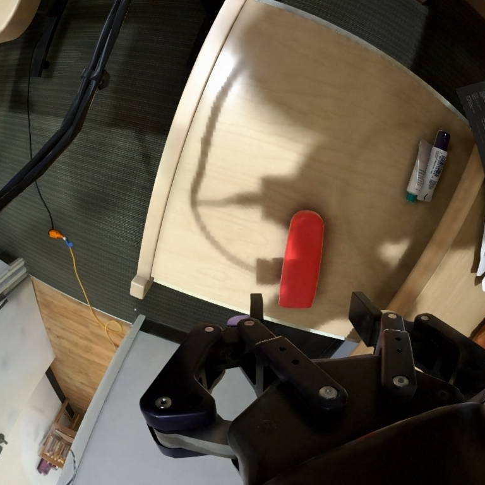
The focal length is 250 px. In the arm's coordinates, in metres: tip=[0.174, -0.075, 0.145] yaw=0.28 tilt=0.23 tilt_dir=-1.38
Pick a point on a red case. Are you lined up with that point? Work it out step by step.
Red case: at (304, 247)
Spot straight below the gripper: (292, 242)
Error right in the image ≈ 0.013 m
Error up in the image ≈ -0.005 m
Image right, in the arm's axes = (cos(yaw), sin(yaw)) = (cos(0.28), sin(0.28)) = (0.961, 0.276)
Image up, in the arm's axes = (-sin(yaw), cos(yaw)) = (-0.276, 0.961)
Move = error right · image right + error up · image up = 0.013 · (0.961, 0.276) + (-0.005) · (-0.276, 0.961) = (0.014, -0.001) m
Goal = tip + move = (0.174, -0.075) + (0.014, -0.001) = (0.188, -0.076) m
Length of the move = √(0.014² + (-0.001)²) = 0.014 m
Lined up (within 0.02 m)? 0.014 < 0.02, so yes
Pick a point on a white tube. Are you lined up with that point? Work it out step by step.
White tube: at (417, 176)
Spot straight below the gripper: (292, 242)
Error right in the image ≈ 0.132 m
Error up in the image ≈ 0.076 m
Image right, in the arm's axes = (cos(yaw), sin(yaw)) = (cos(0.28), sin(0.28)) = (0.961, 0.276)
Image up, in the arm's axes = (-sin(yaw), cos(yaw)) = (-0.276, 0.961)
Move = error right · image right + error up · image up = 0.132 · (0.961, 0.276) + 0.076 · (-0.276, 0.961) = (0.106, 0.109) m
Goal = tip + move = (0.174, -0.075) + (0.106, 0.109) = (0.280, 0.034) m
Length of the move = √(0.106² + 0.109²) = 0.152 m
Lined up (within 0.02 m)? 0.152 ≥ 0.02, so no
